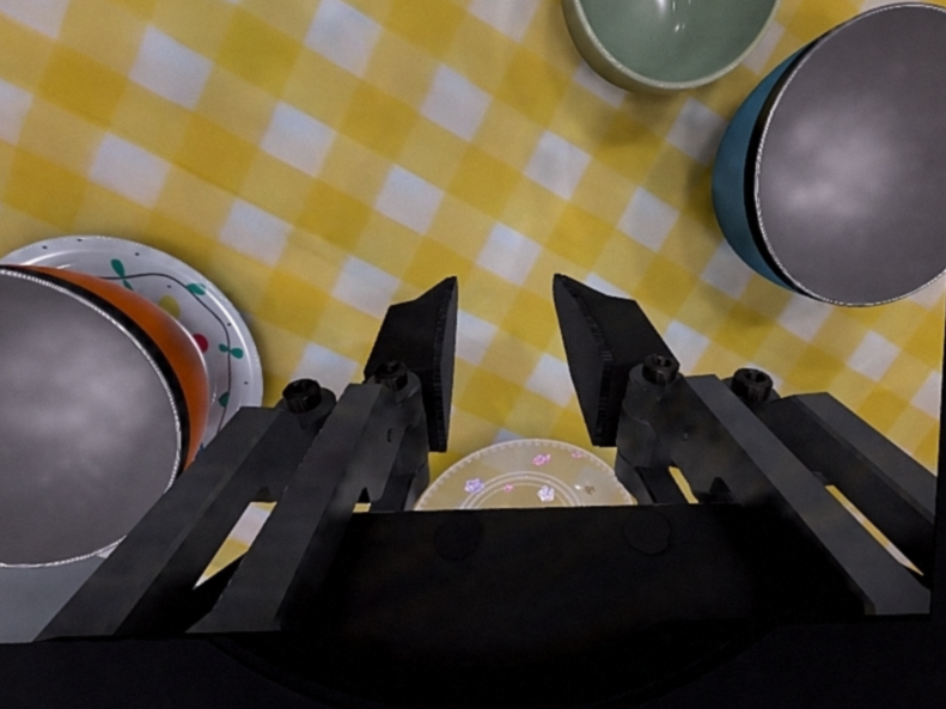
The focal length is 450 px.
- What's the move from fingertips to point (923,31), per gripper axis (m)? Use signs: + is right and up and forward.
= (0.181, 0.074, 0.096)
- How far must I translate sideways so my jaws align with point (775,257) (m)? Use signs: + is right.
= 0.119
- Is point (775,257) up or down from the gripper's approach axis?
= down
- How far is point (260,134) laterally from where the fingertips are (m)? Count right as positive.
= -0.115
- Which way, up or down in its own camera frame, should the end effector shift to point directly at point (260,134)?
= up
